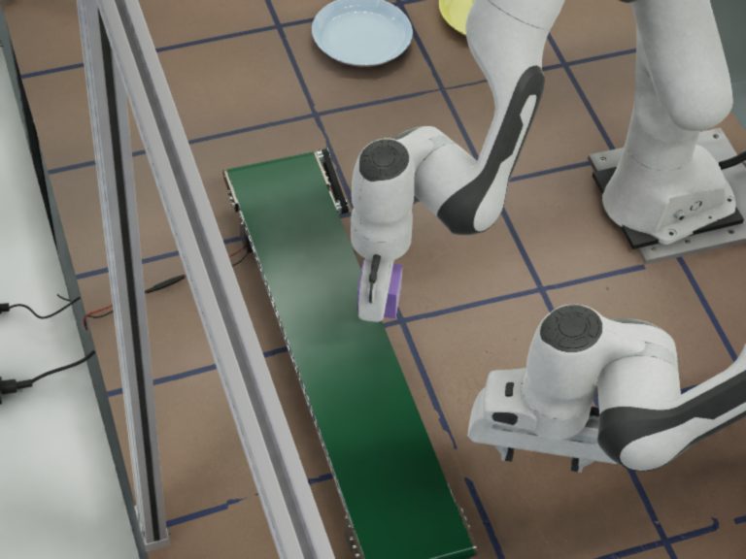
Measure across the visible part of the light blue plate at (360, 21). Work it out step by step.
Actual size ~ 18.5 cm
Edges: (312, 33), (412, 33)
Apparent size = 412 - 312 = 100 px
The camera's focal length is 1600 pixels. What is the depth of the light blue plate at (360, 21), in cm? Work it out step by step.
Distance = focal length * actual size / apparent size = 1600 * 18.5 / 100 = 296.0 cm
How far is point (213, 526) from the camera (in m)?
2.31
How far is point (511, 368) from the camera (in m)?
2.50
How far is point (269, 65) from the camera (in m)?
2.90
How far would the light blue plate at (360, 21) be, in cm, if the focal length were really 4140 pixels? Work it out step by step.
Distance = focal length * actual size / apparent size = 4140 * 18.5 / 100 = 765.9 cm
